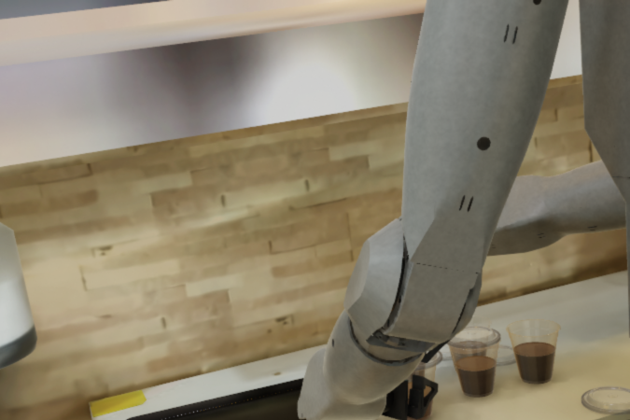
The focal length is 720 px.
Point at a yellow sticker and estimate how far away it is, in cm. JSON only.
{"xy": [123, 402], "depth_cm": 147.3}
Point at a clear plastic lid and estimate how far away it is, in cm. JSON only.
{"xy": [616, 407], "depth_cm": 113.9}
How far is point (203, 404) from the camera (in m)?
1.373
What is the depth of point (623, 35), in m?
0.717
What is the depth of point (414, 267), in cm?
63.0
